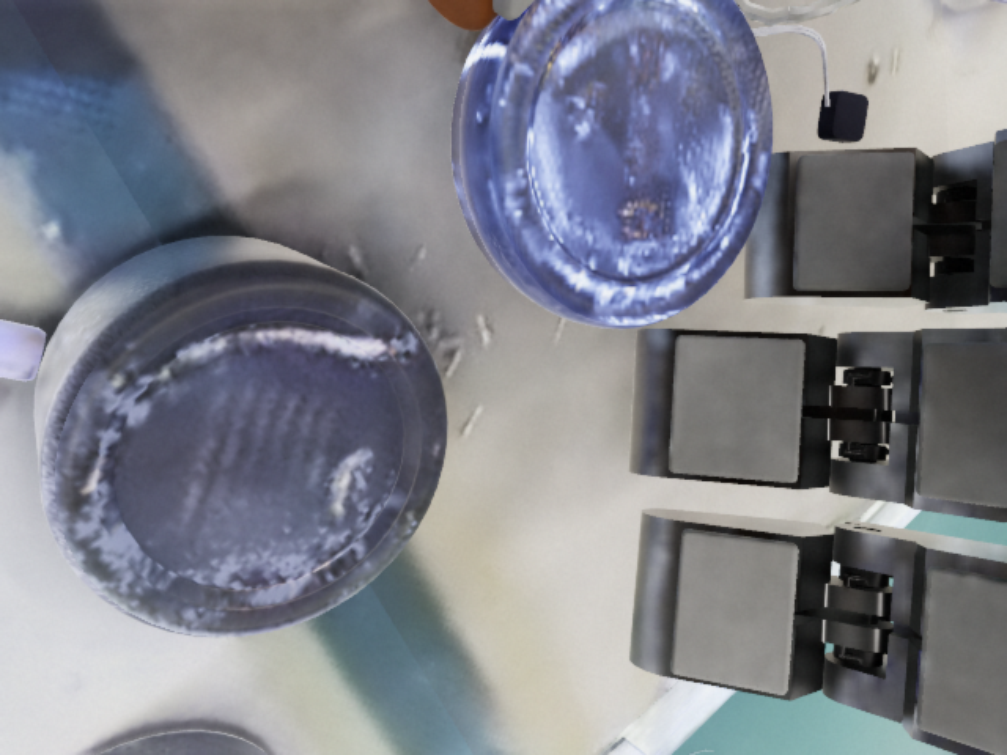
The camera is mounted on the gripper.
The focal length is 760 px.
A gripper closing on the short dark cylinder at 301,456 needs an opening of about 6.2 cm.
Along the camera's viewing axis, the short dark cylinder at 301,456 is 12.5 cm out.
